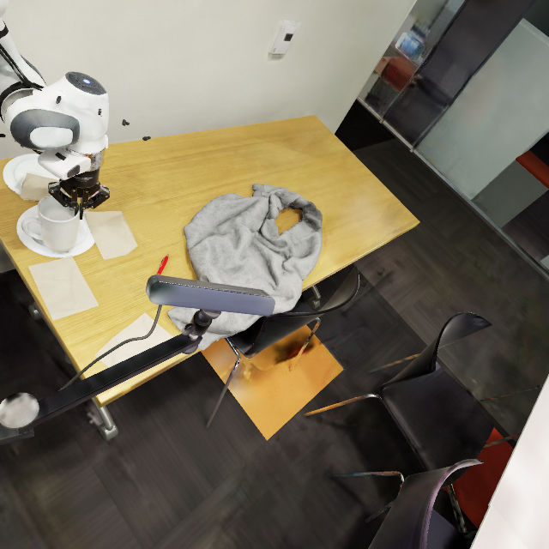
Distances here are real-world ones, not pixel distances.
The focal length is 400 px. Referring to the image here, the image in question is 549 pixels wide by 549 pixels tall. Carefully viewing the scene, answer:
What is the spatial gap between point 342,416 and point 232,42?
1.73 metres

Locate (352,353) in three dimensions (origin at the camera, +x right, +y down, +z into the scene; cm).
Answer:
(44.2, 44.7, 226.2)

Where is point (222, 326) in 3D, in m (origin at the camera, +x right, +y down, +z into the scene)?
(-0.136, 0.136, 1.051)

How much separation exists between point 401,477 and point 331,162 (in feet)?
4.29

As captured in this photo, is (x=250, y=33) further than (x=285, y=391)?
No

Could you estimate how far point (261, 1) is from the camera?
4.781ft

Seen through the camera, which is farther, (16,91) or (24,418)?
(16,91)

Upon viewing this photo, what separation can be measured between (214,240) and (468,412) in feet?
4.37

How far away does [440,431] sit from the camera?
5.380 feet

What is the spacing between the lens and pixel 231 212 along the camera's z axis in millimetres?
1319

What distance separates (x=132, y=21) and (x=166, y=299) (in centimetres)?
111.8

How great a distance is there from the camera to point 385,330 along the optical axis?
247.4cm

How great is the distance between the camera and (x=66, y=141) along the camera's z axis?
0.74 m

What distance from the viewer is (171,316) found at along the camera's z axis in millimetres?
1037

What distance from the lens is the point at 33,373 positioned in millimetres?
1554

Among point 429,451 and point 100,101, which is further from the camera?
point 429,451

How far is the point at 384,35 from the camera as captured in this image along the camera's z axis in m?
2.12

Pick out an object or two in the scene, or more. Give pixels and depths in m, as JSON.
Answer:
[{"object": "beige napkin", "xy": [67, 293], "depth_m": 0.975}, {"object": "white mug", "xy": [55, 231], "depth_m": 0.946}, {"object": "chair", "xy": [262, 334], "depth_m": 1.278}, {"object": "gray cloth", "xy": [233, 230], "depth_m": 1.260}]
